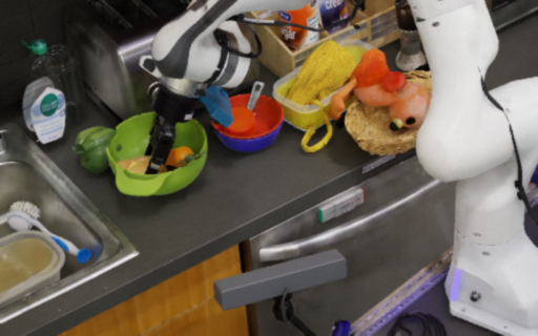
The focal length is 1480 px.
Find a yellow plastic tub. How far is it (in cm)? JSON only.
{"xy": [292, 111], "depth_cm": 283.2}
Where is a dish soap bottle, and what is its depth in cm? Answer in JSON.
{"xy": [45, 92], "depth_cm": 278.2}
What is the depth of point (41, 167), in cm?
282.6
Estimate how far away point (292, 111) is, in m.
2.832
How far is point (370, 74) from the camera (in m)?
2.792
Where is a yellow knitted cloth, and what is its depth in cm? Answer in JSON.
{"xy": [337, 69], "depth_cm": 288.3}
